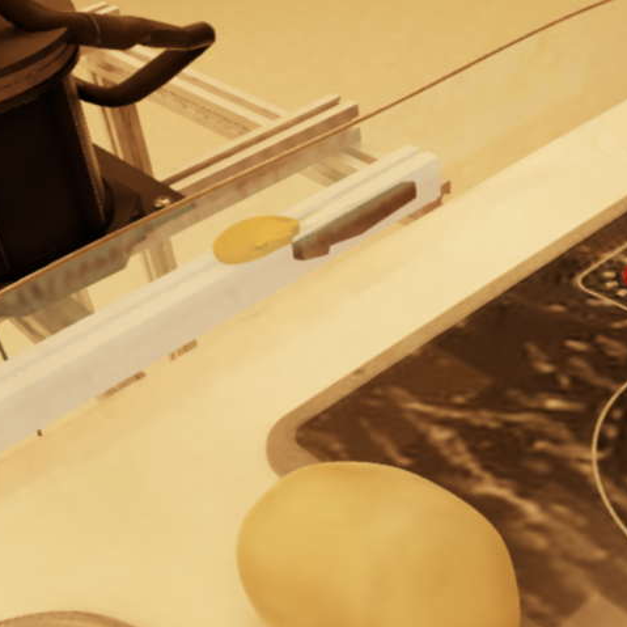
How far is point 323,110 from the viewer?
0.497 metres

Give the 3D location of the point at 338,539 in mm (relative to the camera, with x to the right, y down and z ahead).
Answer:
(4, 41, 170)

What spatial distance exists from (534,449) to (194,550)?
84 mm

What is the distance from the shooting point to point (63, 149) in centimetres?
36.5

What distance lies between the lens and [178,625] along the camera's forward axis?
20.5 cm

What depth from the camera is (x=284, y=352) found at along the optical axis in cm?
27.8

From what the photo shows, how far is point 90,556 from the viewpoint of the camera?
0.224 m

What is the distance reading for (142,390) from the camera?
27.2 cm

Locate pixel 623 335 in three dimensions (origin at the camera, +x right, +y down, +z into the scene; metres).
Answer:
(0.083, 0.006, 0.259)

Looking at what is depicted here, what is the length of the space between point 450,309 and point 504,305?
0.050 feet

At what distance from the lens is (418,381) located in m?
0.254

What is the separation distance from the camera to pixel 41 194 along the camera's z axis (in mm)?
361

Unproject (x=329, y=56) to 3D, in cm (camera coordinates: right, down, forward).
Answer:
(3.6, -55.8, 222.2)

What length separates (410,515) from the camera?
17.2 cm
